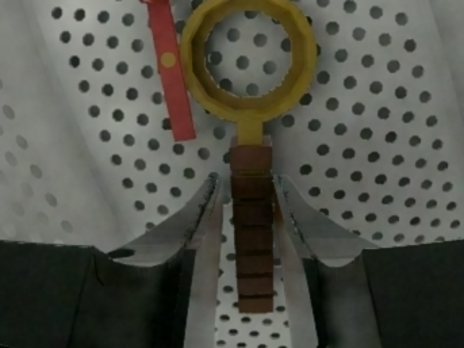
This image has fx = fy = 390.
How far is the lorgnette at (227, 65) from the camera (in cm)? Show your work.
Real size ≈ 5.5 cm
Opposite edges: (157, 68), (316, 62)
Size in the image = √((316 - 157)² + (68 - 62)²) = 159 px
Distance from the camera = focal length × real size / size in the image = 390 × 5.5 / 159 = 13.5 cm
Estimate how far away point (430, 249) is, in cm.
3.4
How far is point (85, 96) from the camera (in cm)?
15.4
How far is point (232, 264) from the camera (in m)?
0.17
